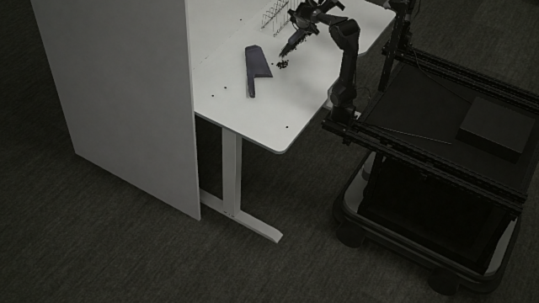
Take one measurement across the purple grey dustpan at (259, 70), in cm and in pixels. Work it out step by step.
Physical size: about 10.9 cm
Edge pixels: (246, 72), (270, 70)
Apparent size = sqrt((270 - 246)^2 + (72 - 70)^2) = 24 px
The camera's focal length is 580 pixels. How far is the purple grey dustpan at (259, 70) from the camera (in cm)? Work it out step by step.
Distance = focal length * physical size / apparent size = 580 * 10.9 / 24 = 263.4 cm
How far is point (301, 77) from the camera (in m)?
2.65
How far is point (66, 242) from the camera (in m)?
2.85
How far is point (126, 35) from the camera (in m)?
2.31
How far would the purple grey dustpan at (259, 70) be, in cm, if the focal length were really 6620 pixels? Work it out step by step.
Distance = focal length * physical size / apparent size = 6620 * 10.9 / 24 = 3006.6 cm
